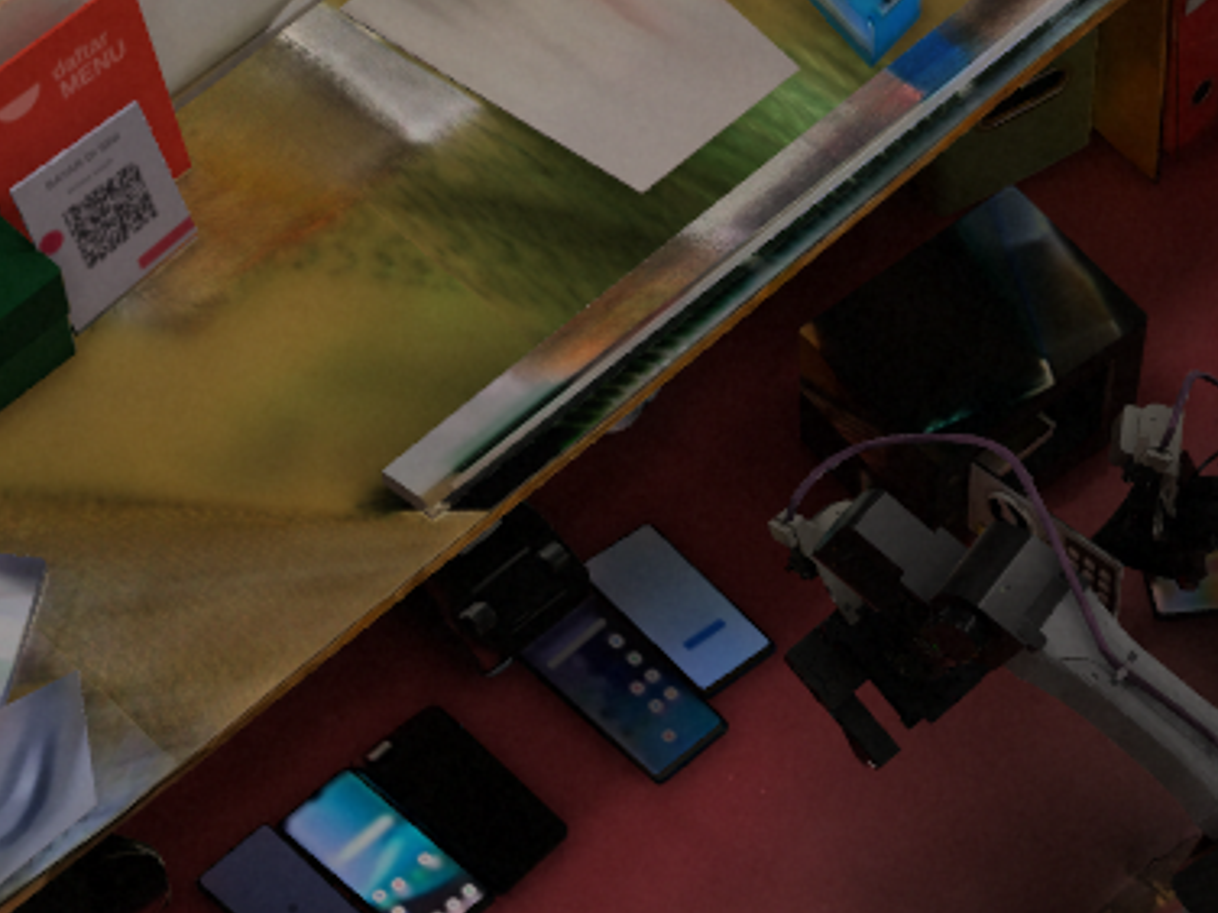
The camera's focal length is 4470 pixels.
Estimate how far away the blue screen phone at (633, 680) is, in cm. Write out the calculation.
Actual size ≈ 8.2 cm
Opposite edges: (590, 728), (658, 654)
Size in pixels = sqrt((658 - 590)^2 + (728 - 654)^2) = 100 px
Depth = focal length * actual size / size in pixels = 4470 * 8.2 / 100 = 366.5 cm
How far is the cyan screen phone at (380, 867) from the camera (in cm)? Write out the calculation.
Actual size ≈ 7.7 cm
Opposite edges: (353, 899), (417, 825)
Size in pixels = sqrt((417 - 353)^2 + (899 - 825)^2) = 98 px
Depth = focal length * actual size / size in pixels = 4470 * 7.7 / 98 = 351.2 cm
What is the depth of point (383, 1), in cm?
330.2
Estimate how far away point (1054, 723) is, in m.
3.445
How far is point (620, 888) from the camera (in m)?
3.384
